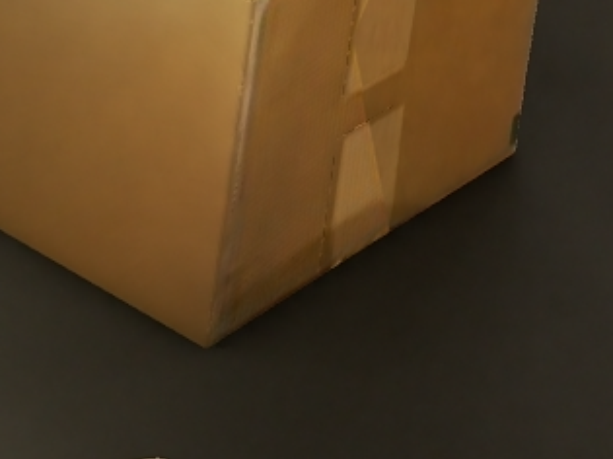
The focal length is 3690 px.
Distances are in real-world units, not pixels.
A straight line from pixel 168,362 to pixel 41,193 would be 0.15m long.
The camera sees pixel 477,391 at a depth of 2.32m.
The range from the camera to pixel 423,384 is 2.32m.
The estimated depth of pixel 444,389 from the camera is 2.31m.
